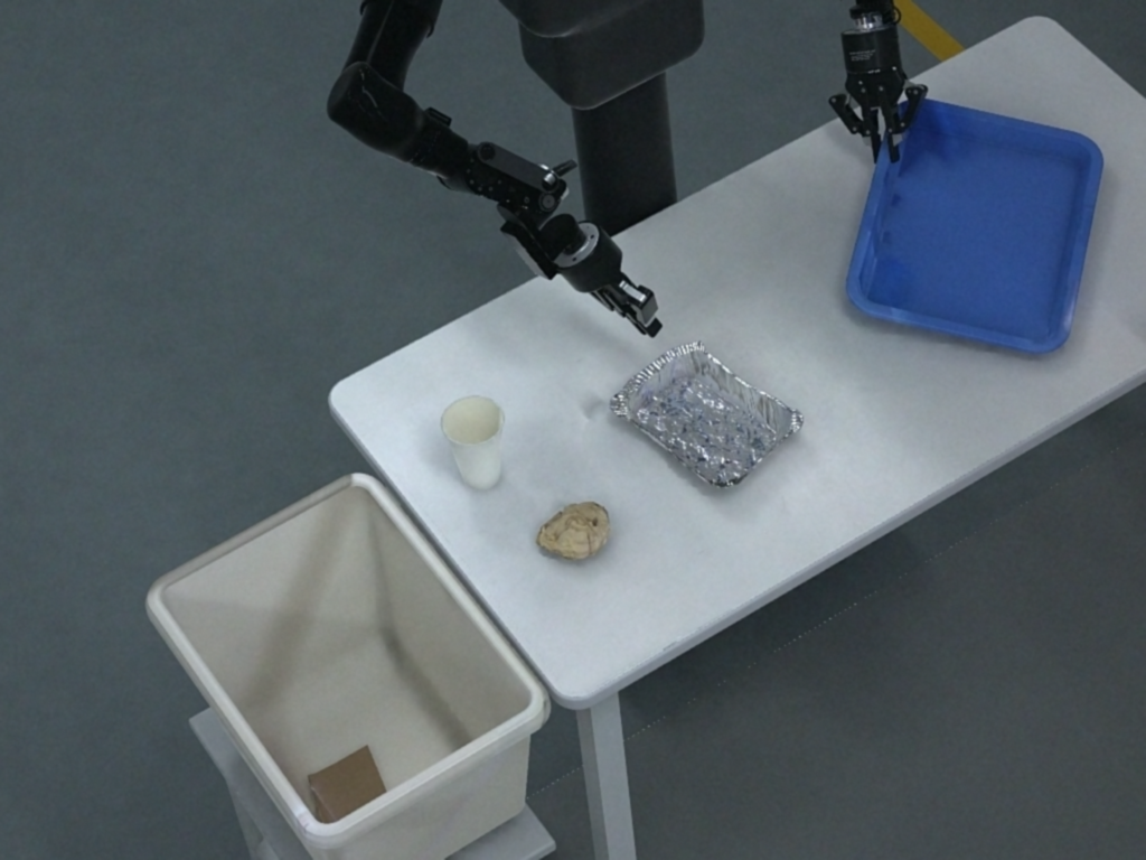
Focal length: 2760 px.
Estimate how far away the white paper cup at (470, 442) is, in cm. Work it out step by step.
Actual span ≈ 6.4 cm
Opposite edges: (449, 442), (501, 442)
Apparent span = 501 − 449 = 52 px
Distance from the camera = focal length × actual span / apparent span = 2760 × 6.4 / 52 = 339.7 cm
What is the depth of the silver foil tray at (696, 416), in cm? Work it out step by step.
Actual span ≈ 19.4 cm
Opposite edges: (645, 367), (766, 457)
Apparent span = √((766 − 645)² + (457 − 367)²) = 151 px
Distance from the camera = focal length × actual span / apparent span = 2760 × 19.4 / 151 = 354.6 cm
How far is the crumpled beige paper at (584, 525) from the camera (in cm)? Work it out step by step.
Actual span ≈ 8.6 cm
Opposite edges: (553, 553), (605, 508)
Apparent span = √((605 − 553)² + (553 − 508)²) = 69 px
Distance from the camera = focal length × actual span / apparent span = 2760 × 8.6 / 69 = 344.0 cm
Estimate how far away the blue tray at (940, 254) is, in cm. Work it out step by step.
Actual span ≈ 29.1 cm
Opposite edges: (867, 199), (1086, 250)
Apparent span = √((1086 − 867)² + (250 − 199)²) = 225 px
Distance from the camera = focal length × actual span / apparent span = 2760 × 29.1 / 225 = 357.0 cm
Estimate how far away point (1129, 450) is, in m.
4.353
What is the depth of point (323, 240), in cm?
476.5
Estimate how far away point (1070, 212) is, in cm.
365.6
